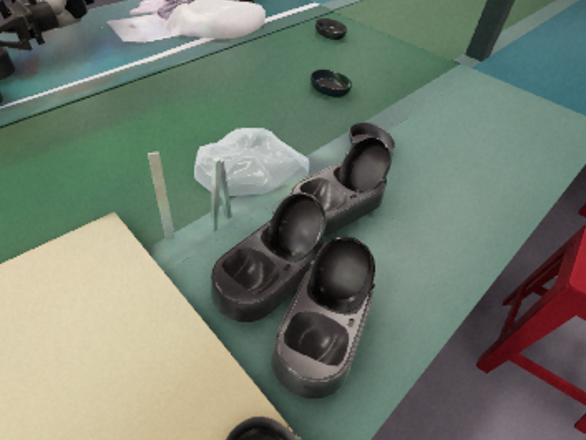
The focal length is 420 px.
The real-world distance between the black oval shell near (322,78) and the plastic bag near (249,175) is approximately 0.415 meters.
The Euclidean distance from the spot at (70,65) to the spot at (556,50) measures 1.280 meters.
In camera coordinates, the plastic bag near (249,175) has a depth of 0.676 meters.
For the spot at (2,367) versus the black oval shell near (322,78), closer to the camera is the spot at (2,367).
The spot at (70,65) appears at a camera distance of 0.914 meters.
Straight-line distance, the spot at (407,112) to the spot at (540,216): 0.341 meters.
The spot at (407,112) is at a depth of 0.908 meters.
